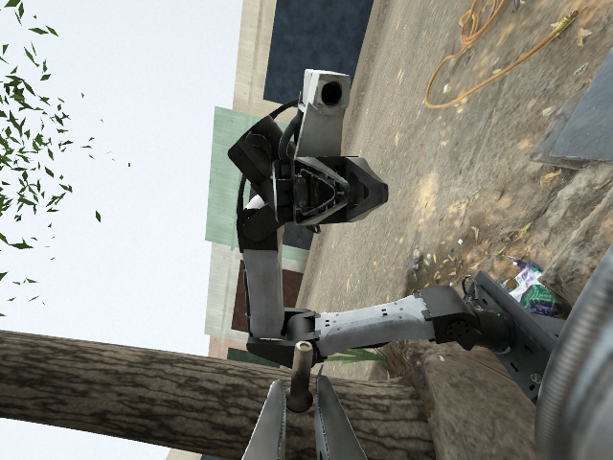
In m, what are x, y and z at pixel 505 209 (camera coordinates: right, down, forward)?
(0.792, -0.082, 0.992)

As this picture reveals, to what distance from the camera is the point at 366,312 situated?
0.443m

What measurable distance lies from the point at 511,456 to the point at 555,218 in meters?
0.594

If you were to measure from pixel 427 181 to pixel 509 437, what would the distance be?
4.642ft

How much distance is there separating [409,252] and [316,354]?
1425 mm

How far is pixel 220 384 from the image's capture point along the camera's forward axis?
722 millimetres

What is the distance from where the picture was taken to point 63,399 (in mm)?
663

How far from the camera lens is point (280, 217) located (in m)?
0.252

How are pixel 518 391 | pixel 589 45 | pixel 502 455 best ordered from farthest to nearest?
1. pixel 589 45
2. pixel 518 391
3. pixel 502 455

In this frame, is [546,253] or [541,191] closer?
[546,253]

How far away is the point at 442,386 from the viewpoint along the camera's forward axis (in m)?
0.623

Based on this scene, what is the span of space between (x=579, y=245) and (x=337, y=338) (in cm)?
52.0

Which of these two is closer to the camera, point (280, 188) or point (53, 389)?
point (280, 188)

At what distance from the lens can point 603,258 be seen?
6.4 cm

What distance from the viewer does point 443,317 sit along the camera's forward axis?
1.268 feet

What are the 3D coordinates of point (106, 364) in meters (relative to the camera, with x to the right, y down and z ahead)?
(-0.583, 0.393, 0.727)

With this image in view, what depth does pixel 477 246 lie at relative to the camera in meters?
1.082
